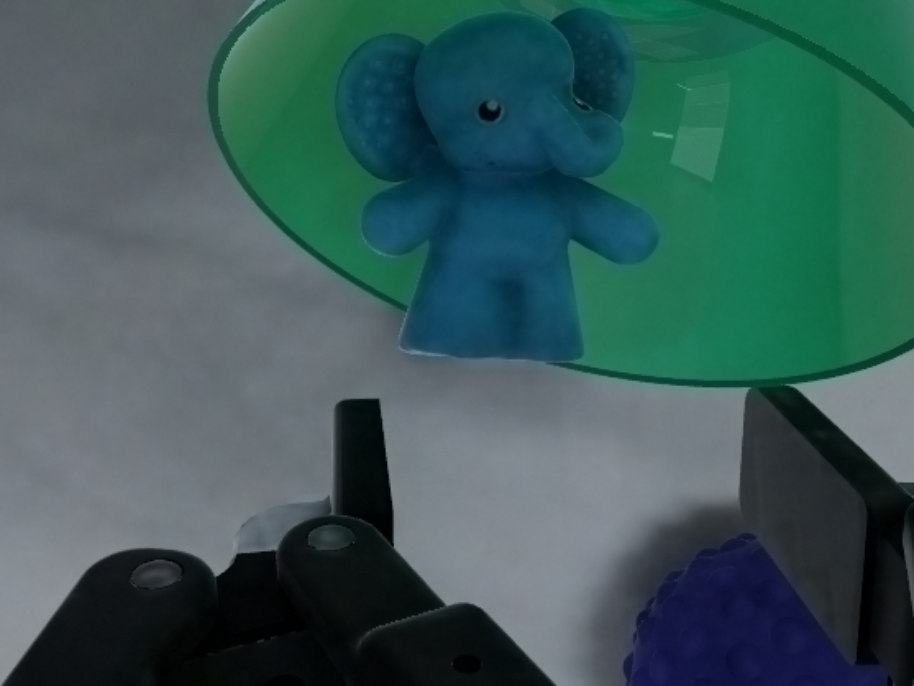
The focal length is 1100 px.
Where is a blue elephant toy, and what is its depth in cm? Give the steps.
Position in the image: (530, 92)
Edge pixels: (474, 15), (525, 360)
Span in the image = √((525 − 474)² + (360 − 15)²) = 349 px
Real span ≈ 8.3 cm
Distance = focal length × real span ÷ span in the image = 1100 × 8.3 ÷ 349 = 26.2 cm
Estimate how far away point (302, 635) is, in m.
0.113
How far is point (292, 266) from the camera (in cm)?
29.6
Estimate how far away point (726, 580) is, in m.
0.273
